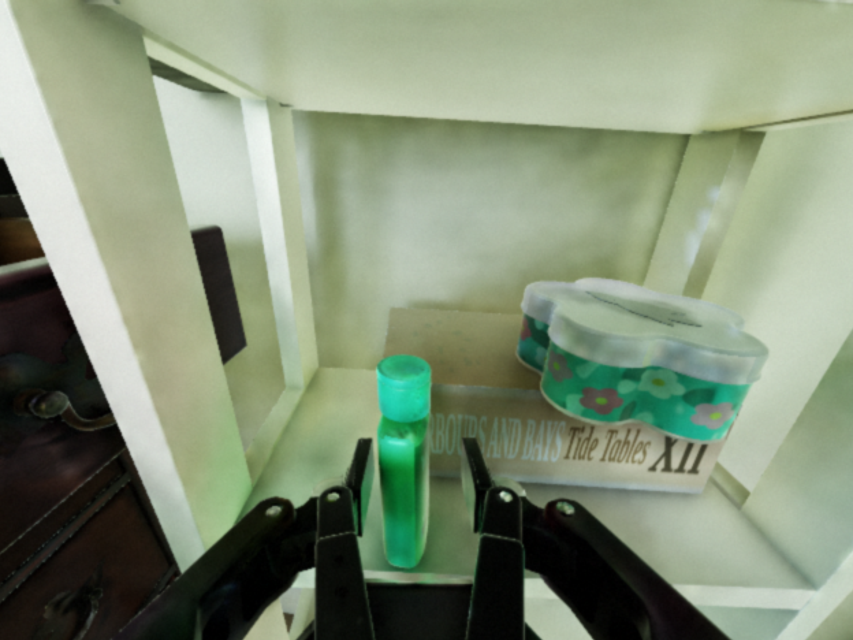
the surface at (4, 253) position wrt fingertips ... Left by 30.5 cm / up by 10.1 cm / forward by 10.0 cm.
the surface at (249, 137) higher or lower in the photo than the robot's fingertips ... Higher.
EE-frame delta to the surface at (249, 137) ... Left by 10.7 cm / up by 17.2 cm / forward by 7.9 cm.
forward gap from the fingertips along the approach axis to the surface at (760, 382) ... 16.4 cm.
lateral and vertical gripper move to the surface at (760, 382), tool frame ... Right by 34.5 cm / down by 2.3 cm.
